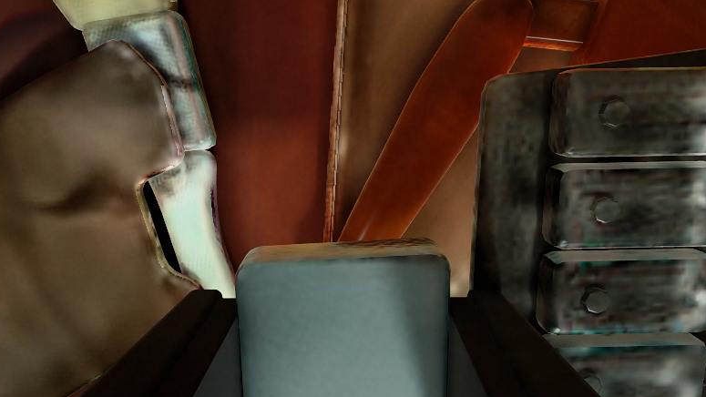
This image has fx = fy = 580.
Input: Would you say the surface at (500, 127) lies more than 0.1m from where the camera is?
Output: no
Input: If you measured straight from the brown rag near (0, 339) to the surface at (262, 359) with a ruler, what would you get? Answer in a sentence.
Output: The estimated distance from the surface at (262, 359) to the brown rag near (0, 339) is 0.118m.
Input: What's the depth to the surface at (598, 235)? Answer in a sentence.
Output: Seen from the camera, the surface at (598, 235) lies at a depth of 0.066m.
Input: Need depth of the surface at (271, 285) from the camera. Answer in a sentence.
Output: The z-distance from the camera to the surface at (271, 285) is 0.065m.
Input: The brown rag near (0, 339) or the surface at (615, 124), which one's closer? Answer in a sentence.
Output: Out of the surface at (615, 124) and the brown rag near (0, 339), closest to the camera is the surface at (615, 124).
